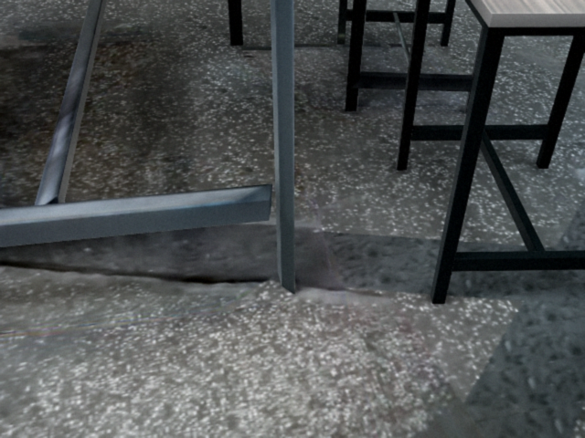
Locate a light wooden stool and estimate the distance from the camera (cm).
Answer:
[494,22], 61.3 cm

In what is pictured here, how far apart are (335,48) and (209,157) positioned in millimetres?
562

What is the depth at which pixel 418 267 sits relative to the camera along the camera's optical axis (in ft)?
3.15

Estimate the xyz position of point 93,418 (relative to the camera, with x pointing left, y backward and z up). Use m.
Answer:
(0.238, -0.749, -0.239)

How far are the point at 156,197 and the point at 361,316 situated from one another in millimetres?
328

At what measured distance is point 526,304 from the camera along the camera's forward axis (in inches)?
35.58

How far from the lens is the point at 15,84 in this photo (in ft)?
4.65

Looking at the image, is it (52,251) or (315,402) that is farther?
(52,251)

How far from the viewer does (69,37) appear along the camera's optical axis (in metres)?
1.61

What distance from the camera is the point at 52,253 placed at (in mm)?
980

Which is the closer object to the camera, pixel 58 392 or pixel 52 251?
pixel 58 392

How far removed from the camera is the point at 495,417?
0.76 meters

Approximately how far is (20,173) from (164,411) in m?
0.60

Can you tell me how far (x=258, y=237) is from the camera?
1.01 metres

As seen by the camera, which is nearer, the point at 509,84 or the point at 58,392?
the point at 58,392

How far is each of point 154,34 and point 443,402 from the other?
4.095 ft

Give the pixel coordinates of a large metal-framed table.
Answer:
(118, 214)

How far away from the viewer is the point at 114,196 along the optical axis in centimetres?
109.2

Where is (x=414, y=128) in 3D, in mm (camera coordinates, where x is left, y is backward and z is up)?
(-217, -1113, 162)
